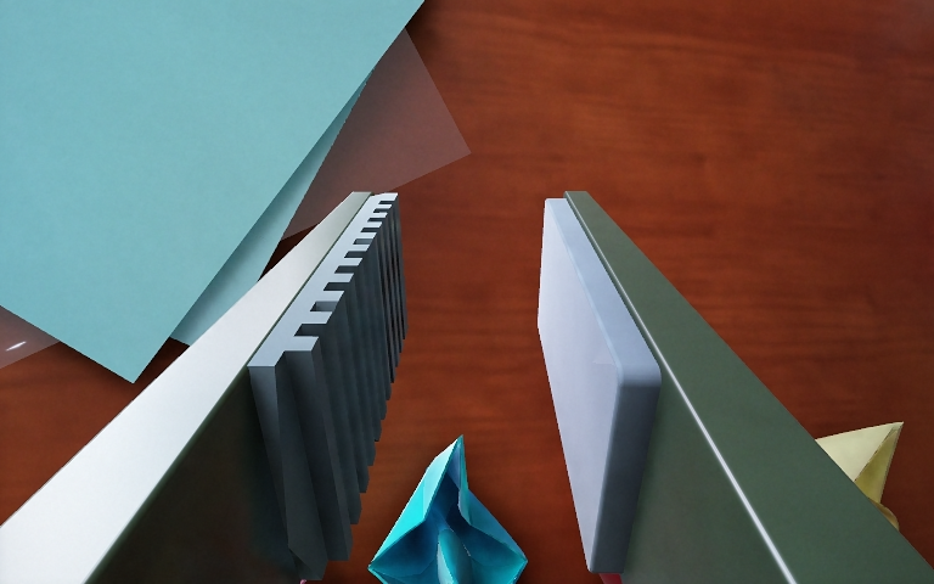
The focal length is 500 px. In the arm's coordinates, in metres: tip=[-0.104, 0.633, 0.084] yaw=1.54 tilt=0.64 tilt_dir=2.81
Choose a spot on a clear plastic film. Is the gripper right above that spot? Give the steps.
Clear plastic film: at (411, 123)
Where the gripper would land: (420, 312)
Error right in the image ≈ -0.005 m
Error up in the image ≈ 0.063 m
Image right, in the arm's axes = (cos(yaw), sin(yaw)) = (cos(1.54), sin(1.54)) = (0.031, 1.000)
Image up, in the arm's axes = (-sin(yaw), cos(yaw)) = (-1.000, 0.031)
Move = error right × image right + error up × image up = -0.005 × (0.031, 1.000) + 0.063 × (-1.000, 0.031) = (-0.063, -0.003) m
Target = tip + move = (-0.104, 0.633) + (-0.063, -0.003) = (-0.167, 0.630) m
Distance to move = √((-0.063)² + (-0.003)²) = 0.063 m
Lined up (within 0.02 m)? 0.063 ≥ 0.02, so no
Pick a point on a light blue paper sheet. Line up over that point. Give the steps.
Light blue paper sheet: at (246, 271)
Where the gripper would land: (420, 312)
Error right in the image ≈ -0.052 m
Error up in the image ≈ 0.009 m
Image right, in the arm's axes = (cos(yaw), sin(yaw)) = (cos(1.54), sin(1.54)) = (0.031, 1.000)
Image up, in the arm's axes = (-sin(yaw), cos(yaw)) = (-1.000, 0.031)
Move = error right × image right + error up × image up = -0.052 × (0.031, 1.000) + 0.009 × (-1.000, 0.031) = (-0.011, -0.052) m
Target = tip + move = (-0.104, 0.633) + (-0.011, -0.052) = (-0.115, 0.581) m
Distance to move = √((-0.011)² + (-0.052)²) = 0.053 m
Lined up already (within 0.02 m)? 0.053 ≥ 0.02, so no
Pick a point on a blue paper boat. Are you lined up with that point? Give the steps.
Blue paper boat: at (460, 552)
Where the gripper would land: (420, 312)
Error right in the image ≈ 0.010 m
Error up in the image ≈ -0.067 m
Image right, in the arm's axes = (cos(yaw), sin(yaw)) = (cos(1.54), sin(1.54)) = (0.031, 1.000)
Image up, in the arm's axes = (-sin(yaw), cos(yaw)) = (-1.000, 0.031)
Move = error right × image right + error up × image up = 0.010 × (0.031, 1.000) + (-0.067) × (-1.000, 0.031) = (0.067, 0.008) m
Target = tip + move = (-0.104, 0.633) + (0.067, 0.008) = (-0.037, 0.641) m
Distance to move = √(0.067² + 0.008²) = 0.067 m
Lined up (within 0.02 m)? 0.067 ≥ 0.02, so no
